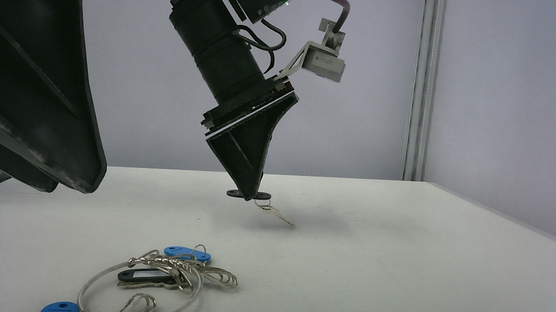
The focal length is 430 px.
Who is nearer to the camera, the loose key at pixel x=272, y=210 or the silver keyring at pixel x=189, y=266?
The silver keyring
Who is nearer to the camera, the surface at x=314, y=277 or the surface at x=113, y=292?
The surface at x=113, y=292
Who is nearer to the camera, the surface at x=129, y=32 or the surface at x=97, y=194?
The surface at x=97, y=194
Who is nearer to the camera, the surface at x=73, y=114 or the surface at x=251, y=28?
The surface at x=73, y=114
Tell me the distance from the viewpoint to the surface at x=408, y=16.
0.879 m
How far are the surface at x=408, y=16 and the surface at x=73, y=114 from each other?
0.833 m
